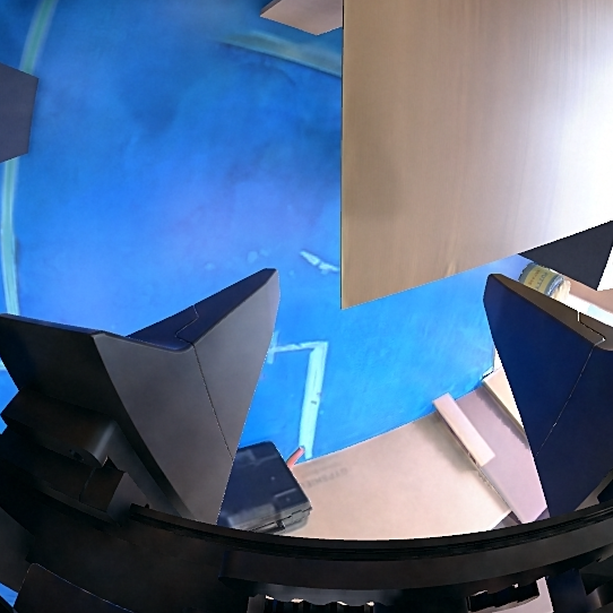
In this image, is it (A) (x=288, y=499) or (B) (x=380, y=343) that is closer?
(A) (x=288, y=499)

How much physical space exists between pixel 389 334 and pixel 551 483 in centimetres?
111.8

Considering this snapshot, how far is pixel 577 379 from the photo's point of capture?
0.187 ft

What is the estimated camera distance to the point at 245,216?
75.7cm

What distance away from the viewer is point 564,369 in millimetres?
61

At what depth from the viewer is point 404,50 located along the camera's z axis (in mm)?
90

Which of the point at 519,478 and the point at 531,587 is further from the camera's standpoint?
the point at 519,478

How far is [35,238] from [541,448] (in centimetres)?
79.6

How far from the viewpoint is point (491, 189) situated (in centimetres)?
13.5

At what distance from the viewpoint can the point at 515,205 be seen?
0.148m

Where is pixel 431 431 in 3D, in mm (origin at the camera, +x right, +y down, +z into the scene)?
(548, 583, 1486)

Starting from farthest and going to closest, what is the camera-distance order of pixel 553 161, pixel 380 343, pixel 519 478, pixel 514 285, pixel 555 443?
pixel 519 478
pixel 380 343
pixel 553 161
pixel 514 285
pixel 555 443

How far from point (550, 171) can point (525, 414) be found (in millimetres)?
145

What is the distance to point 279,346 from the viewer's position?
965 mm

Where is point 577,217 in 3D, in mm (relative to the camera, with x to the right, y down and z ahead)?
(182, -56, 185)

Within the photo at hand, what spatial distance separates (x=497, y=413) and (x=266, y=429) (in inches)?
47.81

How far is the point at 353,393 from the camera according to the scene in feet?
3.958
